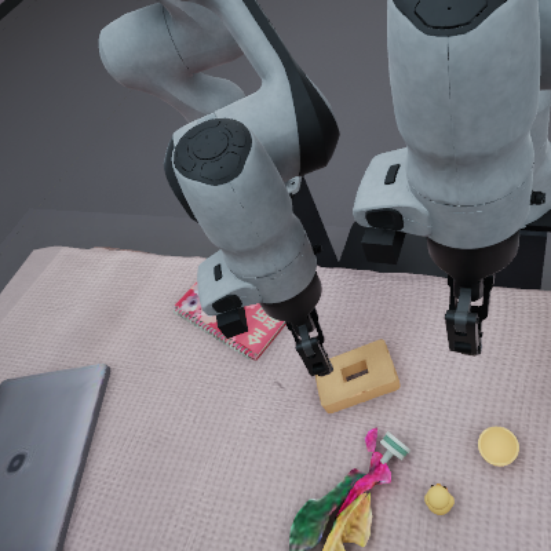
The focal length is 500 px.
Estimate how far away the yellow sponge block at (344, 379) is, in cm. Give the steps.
True size ≈ 11.4 cm
Edge pixels: (318, 389), (392, 363)
Size in pixels = √((392 − 318)² + (389 − 363)²) = 78 px
Depth = focal length × true size ÷ size in pixels = 500 × 11.4 ÷ 78 = 73.1 cm
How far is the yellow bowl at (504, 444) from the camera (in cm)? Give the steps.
True size ≈ 4.9 cm
Edge pixels: (485, 459), (512, 432)
Size in pixels = √((512 − 485)² + (459 − 432)²) = 38 px
Depth = focal length × true size ÷ size in pixels = 500 × 4.9 ÷ 38 = 64.5 cm
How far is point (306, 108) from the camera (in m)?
0.496
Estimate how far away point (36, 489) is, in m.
0.754
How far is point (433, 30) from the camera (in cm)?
25.1
